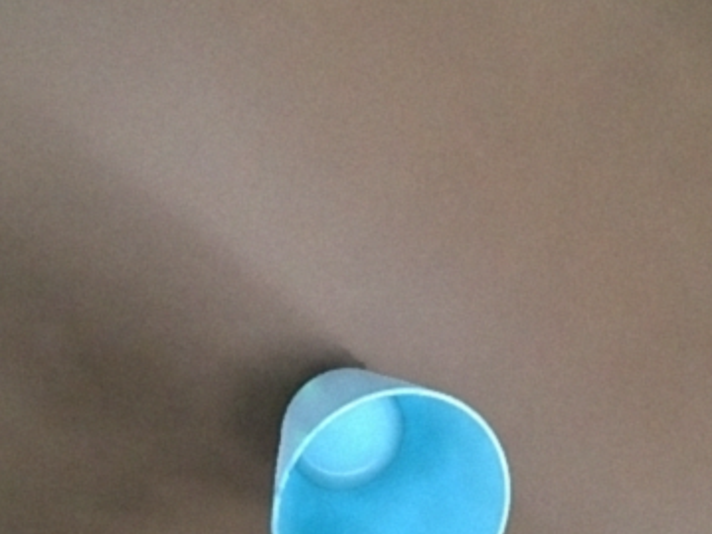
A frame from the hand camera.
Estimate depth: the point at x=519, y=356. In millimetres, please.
251 mm.
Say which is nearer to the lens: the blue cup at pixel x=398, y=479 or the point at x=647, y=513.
The blue cup at pixel x=398, y=479.
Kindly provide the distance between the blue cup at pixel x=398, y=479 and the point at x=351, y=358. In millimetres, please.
58 mm.
